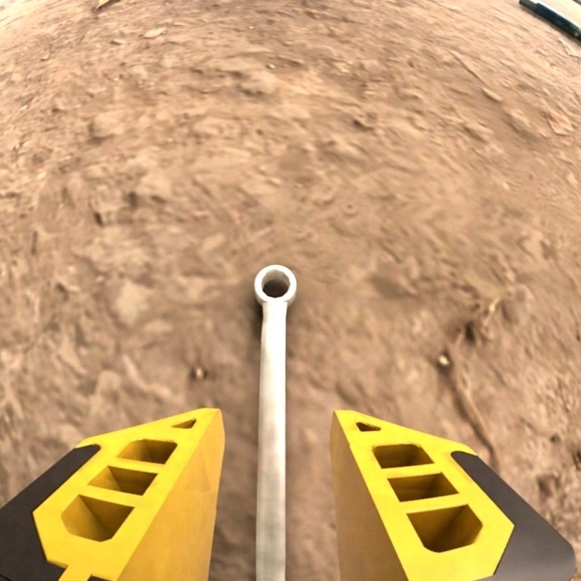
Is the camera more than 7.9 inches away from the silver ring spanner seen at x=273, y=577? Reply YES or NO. NO
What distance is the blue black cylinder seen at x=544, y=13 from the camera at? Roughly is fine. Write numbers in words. Thirteen inches
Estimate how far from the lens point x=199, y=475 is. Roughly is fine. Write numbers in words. Three inches
